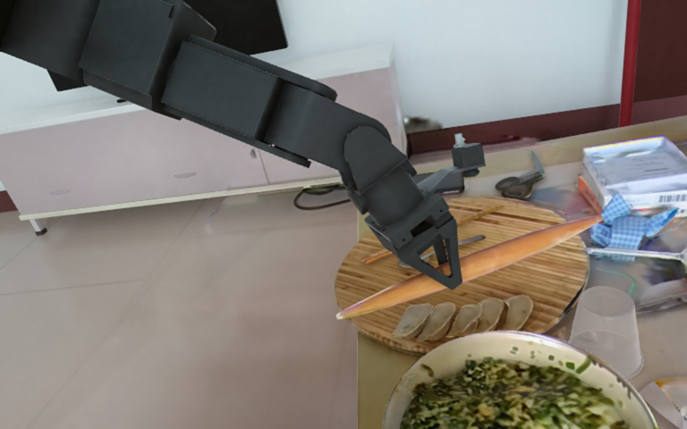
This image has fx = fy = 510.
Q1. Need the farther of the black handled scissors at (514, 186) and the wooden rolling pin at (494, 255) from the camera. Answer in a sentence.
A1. The black handled scissors are deeper.

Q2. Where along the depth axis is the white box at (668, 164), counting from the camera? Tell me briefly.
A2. 73.4 cm from the camera.

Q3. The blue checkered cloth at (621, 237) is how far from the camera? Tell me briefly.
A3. About 67.7 cm from the camera.

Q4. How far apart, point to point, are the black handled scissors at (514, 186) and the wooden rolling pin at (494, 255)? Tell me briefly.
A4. Estimated: 37.9 cm.

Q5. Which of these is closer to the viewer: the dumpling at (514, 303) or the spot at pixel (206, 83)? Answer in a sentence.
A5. The spot at pixel (206, 83) is closest.

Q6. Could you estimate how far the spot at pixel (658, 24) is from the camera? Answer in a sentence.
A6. It's roughly 183.9 cm from the lens.

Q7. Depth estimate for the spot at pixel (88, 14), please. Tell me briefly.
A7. Approximately 48.0 cm.

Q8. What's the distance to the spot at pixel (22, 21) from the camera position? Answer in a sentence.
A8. It's 46.2 cm away.

